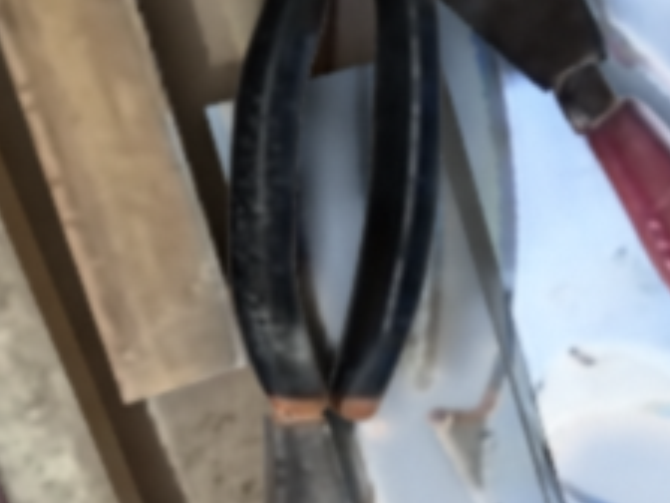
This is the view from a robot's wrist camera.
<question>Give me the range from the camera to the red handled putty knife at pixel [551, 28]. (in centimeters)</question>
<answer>22.9 centimeters</answer>
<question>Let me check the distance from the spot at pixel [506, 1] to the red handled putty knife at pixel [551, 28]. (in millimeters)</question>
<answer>16 millimeters</answer>
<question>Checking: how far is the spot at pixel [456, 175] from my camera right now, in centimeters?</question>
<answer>25.1 centimeters</answer>
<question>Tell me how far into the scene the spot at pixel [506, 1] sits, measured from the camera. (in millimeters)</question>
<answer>227 millimeters</answer>
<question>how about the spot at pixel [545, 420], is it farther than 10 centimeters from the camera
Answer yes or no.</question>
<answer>yes</answer>
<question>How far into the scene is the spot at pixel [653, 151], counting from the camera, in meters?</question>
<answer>0.219 meters</answer>
